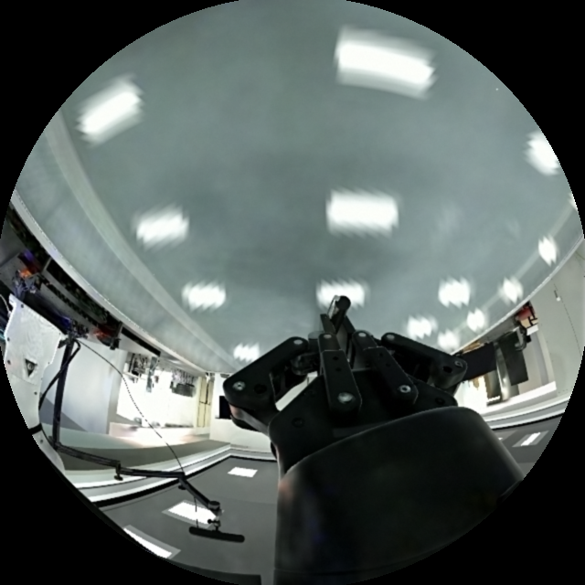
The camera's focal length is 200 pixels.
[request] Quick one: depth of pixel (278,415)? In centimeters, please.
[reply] 6.9 centimeters
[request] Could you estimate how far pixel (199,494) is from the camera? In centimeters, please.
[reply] 41.5 centimeters
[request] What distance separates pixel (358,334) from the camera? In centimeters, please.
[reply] 12.2 centimeters
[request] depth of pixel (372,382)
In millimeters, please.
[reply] 83 millimeters
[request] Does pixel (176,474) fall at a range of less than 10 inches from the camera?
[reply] No
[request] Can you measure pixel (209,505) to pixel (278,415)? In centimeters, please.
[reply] 70.8 centimeters
